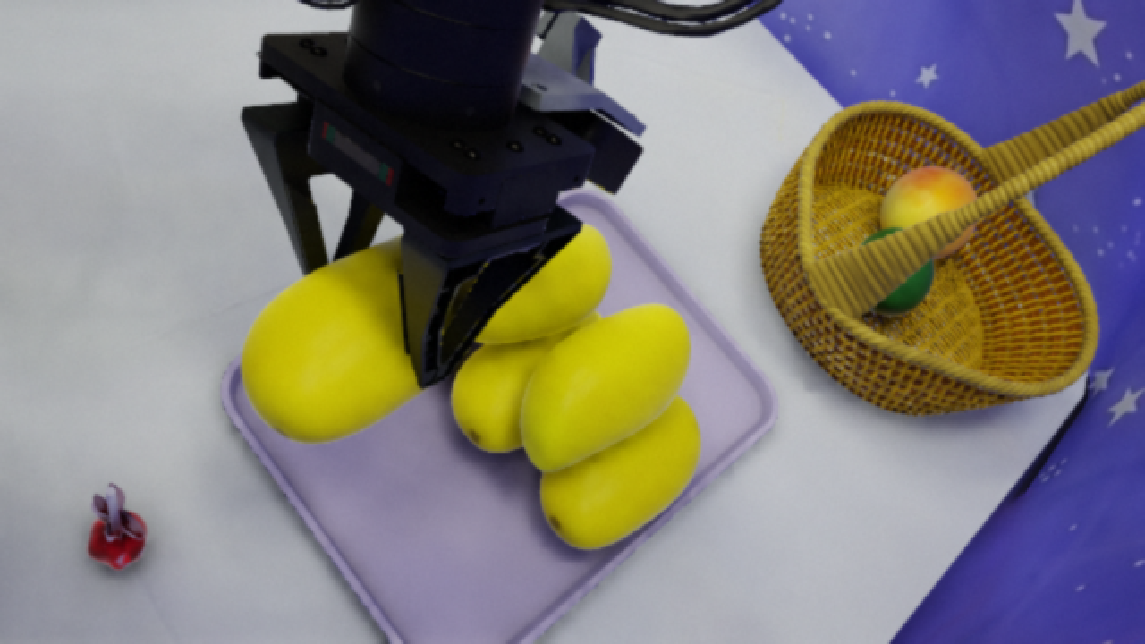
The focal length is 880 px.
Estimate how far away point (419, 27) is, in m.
0.253
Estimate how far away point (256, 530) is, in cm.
43.1
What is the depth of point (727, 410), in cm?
57.2
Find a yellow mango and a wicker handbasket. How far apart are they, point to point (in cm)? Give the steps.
Yellow mango: at (347, 315), depth ≈ 31.0 cm
Wicker handbasket: at (990, 358), depth ≈ 68.0 cm
Difference across the image ≈ 40.3 cm
Depth difference = 68.0 − 31.0 = 37.0 cm
Total distance = √(difference across the image² + depth difference²) = √(40.3² + 37.0²) = 54.7 cm
